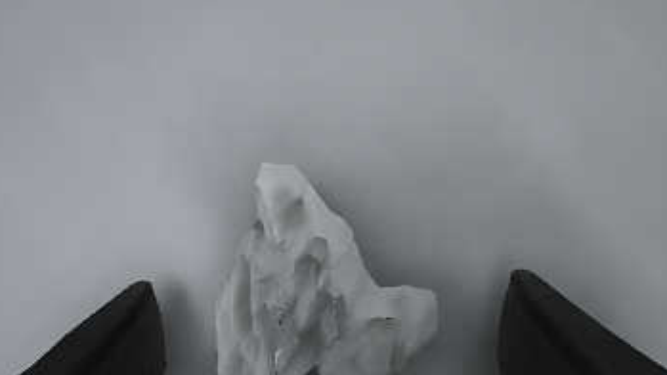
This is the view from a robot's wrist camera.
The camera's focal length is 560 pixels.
Say the depth of the white crumpled tissue located at (293, 266). Answer in metres.
0.108 m
The spot at (528, 71) — depth? Answer in metres.
0.145 m
distance from camera to the spot at (455, 253)? Answer in metres.
0.135 m
Along the viewing direction, how far away is the spot at (310, 142)? Answer in metres.
0.139 m
Find the distance between the spot at (560, 253) and the camera. Answer in metres.
0.136 m
